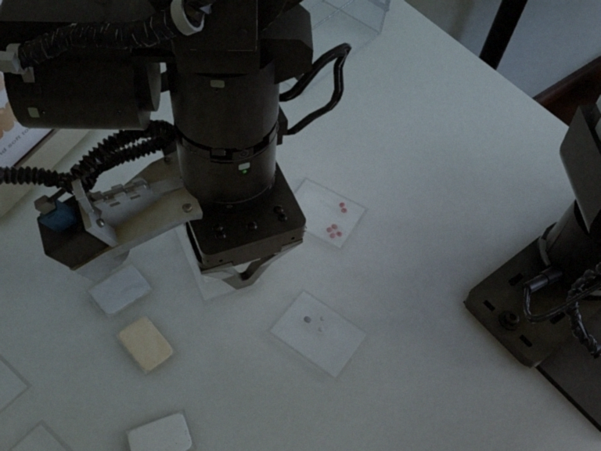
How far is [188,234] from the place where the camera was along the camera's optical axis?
1.226ft

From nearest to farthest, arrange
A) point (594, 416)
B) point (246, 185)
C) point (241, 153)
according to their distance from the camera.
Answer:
point (241, 153)
point (246, 185)
point (594, 416)

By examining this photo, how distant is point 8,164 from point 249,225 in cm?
23.3

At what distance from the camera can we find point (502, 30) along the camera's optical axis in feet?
3.458

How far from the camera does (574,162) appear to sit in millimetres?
398

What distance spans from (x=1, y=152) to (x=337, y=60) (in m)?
0.289

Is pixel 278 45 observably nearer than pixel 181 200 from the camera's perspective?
Yes

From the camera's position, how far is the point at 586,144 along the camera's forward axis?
0.379 metres

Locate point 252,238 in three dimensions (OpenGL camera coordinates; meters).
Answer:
(-0.028, -0.007, -0.351)

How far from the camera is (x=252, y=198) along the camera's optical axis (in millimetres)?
355

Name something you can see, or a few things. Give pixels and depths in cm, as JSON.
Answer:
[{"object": "flat rectangular block", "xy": [114, 293], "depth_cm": 44.0}, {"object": "clear packet", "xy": [299, 319], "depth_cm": 44.1}, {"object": "small tan block", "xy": [149, 350], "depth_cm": 41.7}]

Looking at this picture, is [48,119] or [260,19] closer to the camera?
[260,19]

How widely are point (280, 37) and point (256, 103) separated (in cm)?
3.5

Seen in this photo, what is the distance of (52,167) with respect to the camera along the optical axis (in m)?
0.497

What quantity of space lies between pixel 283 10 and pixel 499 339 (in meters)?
0.303

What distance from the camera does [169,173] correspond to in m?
0.369

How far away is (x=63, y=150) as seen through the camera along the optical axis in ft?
1.651

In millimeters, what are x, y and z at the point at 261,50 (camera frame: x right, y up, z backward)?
(-18, 81, -281)
